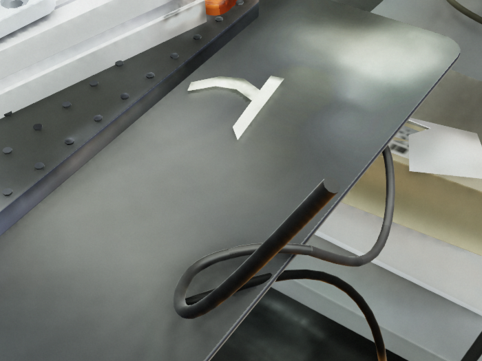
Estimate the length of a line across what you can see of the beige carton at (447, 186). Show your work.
Physical size ≈ 14.8 cm
Edge pixels: (433, 237), (463, 130)
Size in the image = √((463 − 433)² + (237 − 130)²) = 111 px
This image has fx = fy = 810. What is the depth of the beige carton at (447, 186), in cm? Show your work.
Distance from the camera = focal length × physical size ÷ size in the image = 810 × 14.8 ÷ 111 = 108.0 cm
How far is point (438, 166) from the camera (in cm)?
102.9
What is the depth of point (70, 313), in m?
0.404
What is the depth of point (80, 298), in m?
0.410
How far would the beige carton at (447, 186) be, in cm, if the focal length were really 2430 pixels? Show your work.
Distance from the camera = focal length × physical size ÷ size in the image = 2430 × 14.8 ÷ 111 = 324.0 cm
